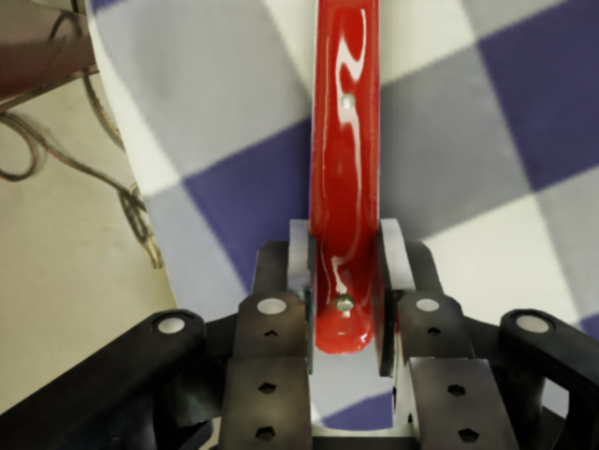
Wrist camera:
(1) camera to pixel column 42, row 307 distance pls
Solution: Seen from the camera, pixel column 42, row 307 lies at a depth of 108.0 centimetres.
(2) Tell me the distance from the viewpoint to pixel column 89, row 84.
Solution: The distance from the camera to pixel column 89, row 84 comes out to 91.6 centimetres.
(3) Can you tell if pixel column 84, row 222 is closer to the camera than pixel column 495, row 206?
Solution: nope
